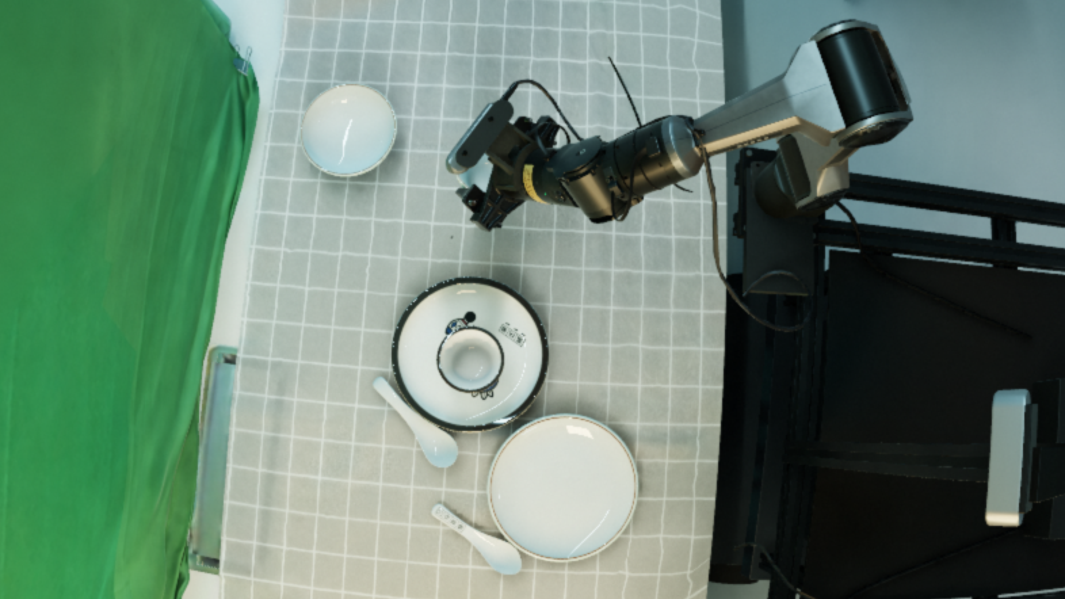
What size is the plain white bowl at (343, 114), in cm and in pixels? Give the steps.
Actual size ≈ 12.7 cm
Opposite edges: (299, 129), (396, 129)
Size in the image = 396 − 299 = 97 px
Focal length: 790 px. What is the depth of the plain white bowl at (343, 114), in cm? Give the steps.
Depth = focal length × actual size ÷ size in the image = 790 × 12.7 ÷ 97 = 103.4 cm
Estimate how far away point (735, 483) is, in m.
1.40
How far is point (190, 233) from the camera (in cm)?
92.2
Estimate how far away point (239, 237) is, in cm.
101.0
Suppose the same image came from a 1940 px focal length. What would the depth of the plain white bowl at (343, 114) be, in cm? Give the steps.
Depth = focal length × actual size ÷ size in the image = 1940 × 12.7 ÷ 97 = 254.0 cm
